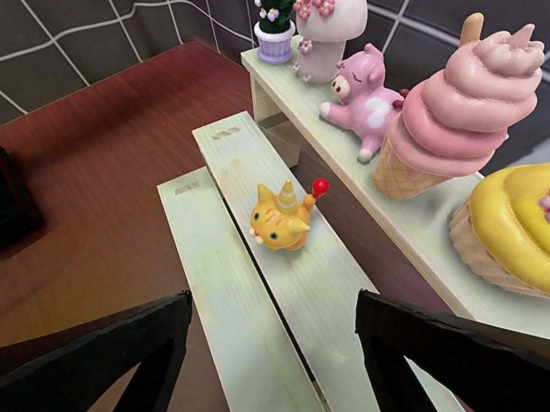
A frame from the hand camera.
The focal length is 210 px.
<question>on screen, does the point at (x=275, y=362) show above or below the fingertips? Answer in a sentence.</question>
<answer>The point at (x=275, y=362) appears below the fingertips in the photo.</answer>
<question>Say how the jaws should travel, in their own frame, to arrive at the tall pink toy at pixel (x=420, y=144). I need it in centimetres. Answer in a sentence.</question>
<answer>Seen from the gripper's frame, the fingertips reach the tall pink toy at pixel (x=420, y=144) by moving 5.5 centimetres right, 5.6 centimetres up and 1.5 centimetres forward.</answer>
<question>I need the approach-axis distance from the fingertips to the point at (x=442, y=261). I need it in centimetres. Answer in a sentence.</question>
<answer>Counting only the direction the gripper points, the point at (x=442, y=261) is ahead of the jaw tips by 2.6 centimetres.</answer>
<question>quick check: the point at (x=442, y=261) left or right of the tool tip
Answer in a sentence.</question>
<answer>Aligning the TCP with the point at (x=442, y=261) requires a shift to the right.</answer>
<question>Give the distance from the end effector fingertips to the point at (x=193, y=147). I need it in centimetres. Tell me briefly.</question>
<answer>Distance from the fingertips to the point at (x=193, y=147): 33.9 centimetres.</answer>
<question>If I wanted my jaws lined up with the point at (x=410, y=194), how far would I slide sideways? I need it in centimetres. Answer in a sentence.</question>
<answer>Laterally, the point at (x=410, y=194) lies away from the gripper tips by 6.8 centimetres right.</answer>
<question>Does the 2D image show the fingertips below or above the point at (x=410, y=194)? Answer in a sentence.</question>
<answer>In the 2D image, the fingertips are below the point at (x=410, y=194).</answer>
